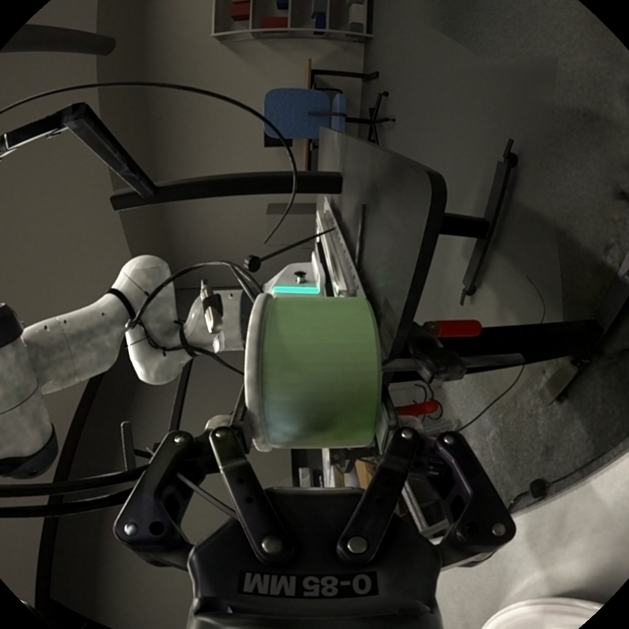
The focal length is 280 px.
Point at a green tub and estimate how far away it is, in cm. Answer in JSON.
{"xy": [325, 340], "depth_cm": 14.1}
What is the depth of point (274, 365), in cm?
13.5
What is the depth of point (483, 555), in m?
0.061
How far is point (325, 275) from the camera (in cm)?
47.0
